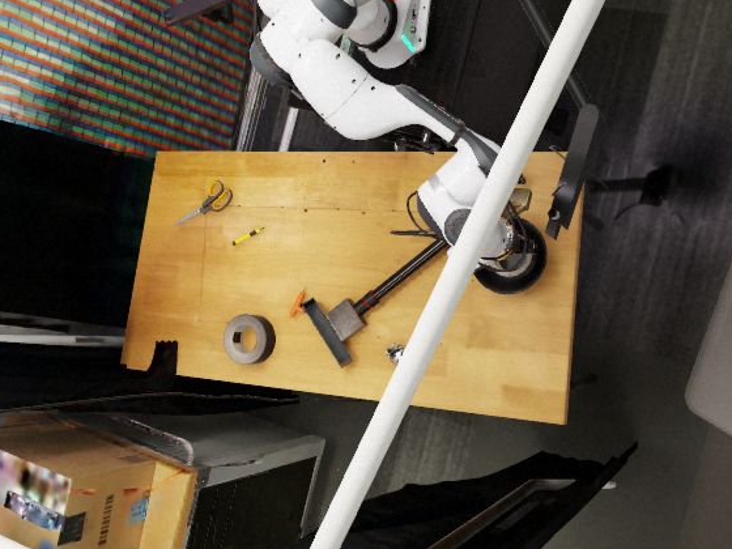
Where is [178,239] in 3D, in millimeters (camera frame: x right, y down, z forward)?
(-501, -92, 2344)

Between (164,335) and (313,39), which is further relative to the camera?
(164,335)

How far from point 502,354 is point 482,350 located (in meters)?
0.05

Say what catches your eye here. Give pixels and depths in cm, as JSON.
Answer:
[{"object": "dark grey tape roll", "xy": [260, 330], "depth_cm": 216.8}, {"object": "scissors", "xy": [203, 208], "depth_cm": 231.2}]

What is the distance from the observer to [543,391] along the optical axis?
6.289 feet

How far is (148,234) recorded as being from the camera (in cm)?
238.7

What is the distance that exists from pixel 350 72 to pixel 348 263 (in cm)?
72.1

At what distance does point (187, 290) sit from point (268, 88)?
1129mm

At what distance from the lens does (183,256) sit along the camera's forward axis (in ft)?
7.66

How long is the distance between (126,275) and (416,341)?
196.6 centimetres

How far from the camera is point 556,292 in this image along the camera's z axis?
192.1 cm

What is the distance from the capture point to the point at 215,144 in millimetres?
3079

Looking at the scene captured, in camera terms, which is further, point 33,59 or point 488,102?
point 33,59

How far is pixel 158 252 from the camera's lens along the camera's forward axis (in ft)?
7.77

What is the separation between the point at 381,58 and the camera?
6.913 ft

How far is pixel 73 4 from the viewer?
2382 millimetres

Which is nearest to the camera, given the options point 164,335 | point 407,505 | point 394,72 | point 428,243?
point 407,505

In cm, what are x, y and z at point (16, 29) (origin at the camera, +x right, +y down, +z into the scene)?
(-88.5, -62.0, 222.8)
